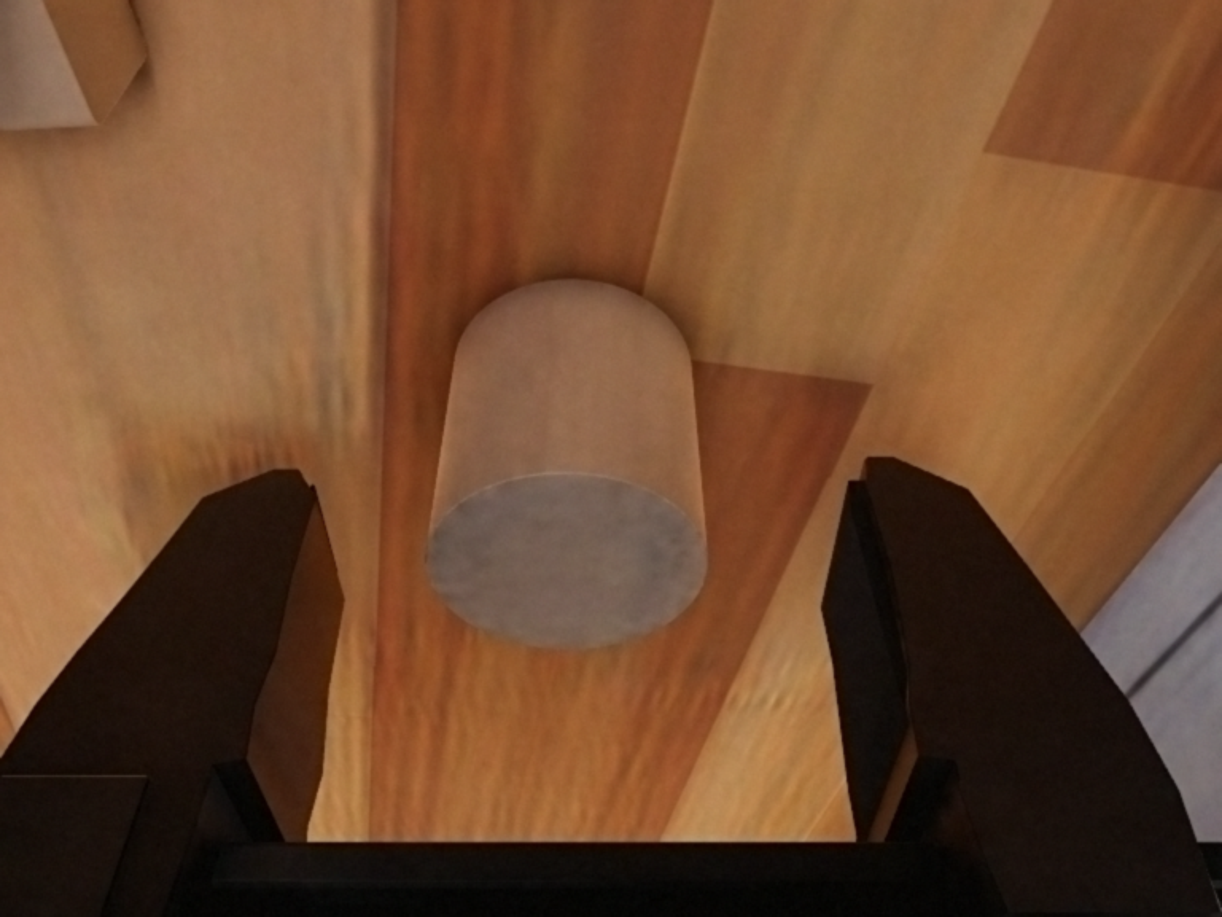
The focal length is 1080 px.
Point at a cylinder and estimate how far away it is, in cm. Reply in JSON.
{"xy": [556, 400], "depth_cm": 10.5}
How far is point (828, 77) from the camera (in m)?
0.103
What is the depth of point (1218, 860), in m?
0.080
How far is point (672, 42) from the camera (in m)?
0.101
